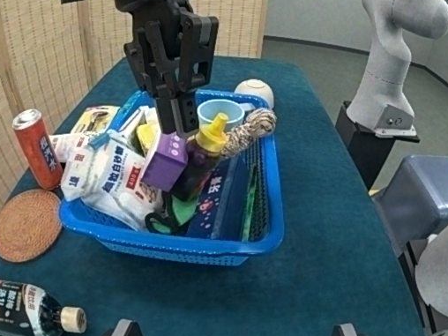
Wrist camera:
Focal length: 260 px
What move in the gripper's own frame would carry the fingertips to the dark bottle at [31, 319]?
=> 8.9 inches left, 4.5 inches down and 2.1 inches forward
Would you need to slide right to line up with the brown woven coaster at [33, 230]? (Y/N)
=> N
Would you need to slide right to line up with the purple box at [166, 168]? (Y/N)
=> N
Which one is the hand closer to, pixel [146, 300] or the red can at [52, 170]?
=> Pixel [146, 300]
Tell the distance of the fingers tips to pixel [114, 272].
=> 11.2 inches
